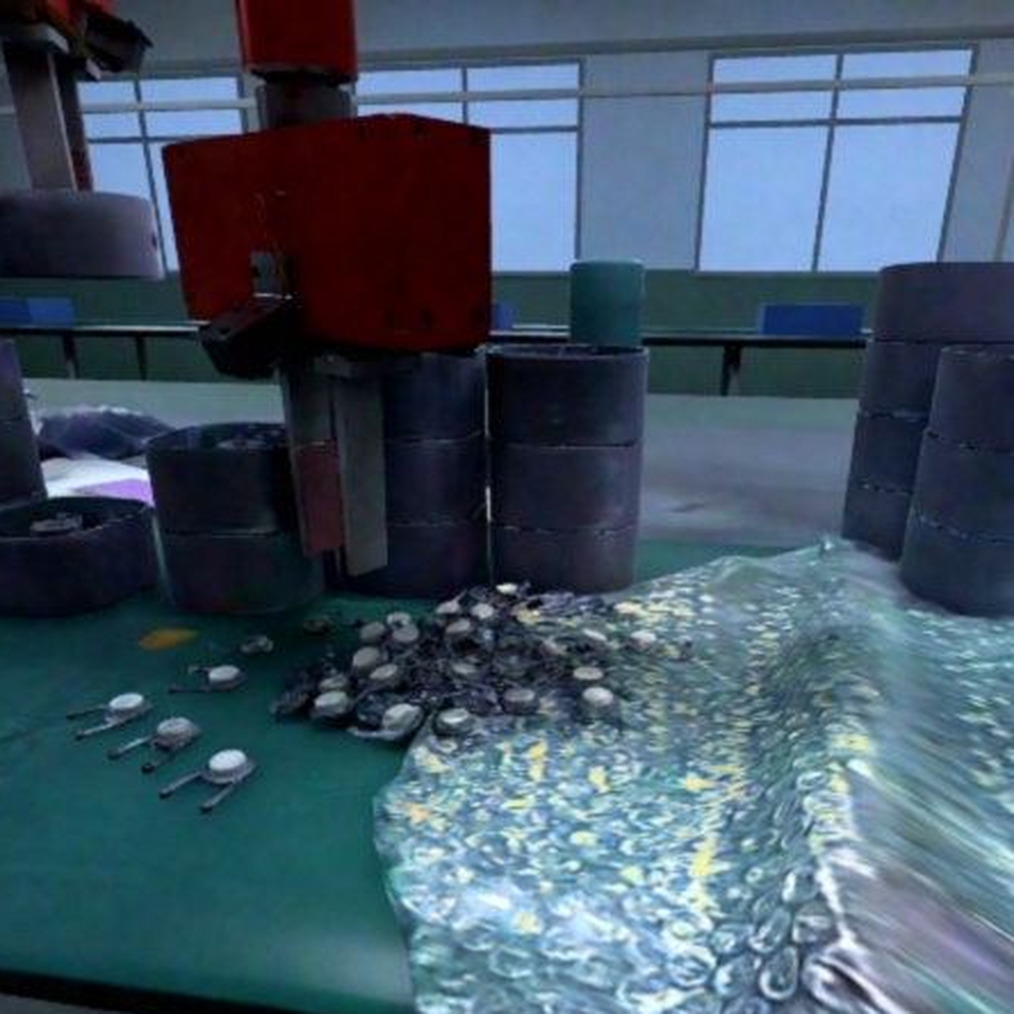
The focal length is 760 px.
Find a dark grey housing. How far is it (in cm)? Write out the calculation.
Position in the image: (520, 397)
Edges: (488, 395), (647, 395)
Span in pixels = 647 − 488 = 159 px
Actual span ≈ 7.8 cm
Distance = focal length × actual span / span in pixels = 760 × 7.8 / 159 = 37.3 cm
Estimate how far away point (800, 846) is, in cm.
18.7
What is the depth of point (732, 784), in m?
0.243
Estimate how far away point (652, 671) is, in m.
0.319
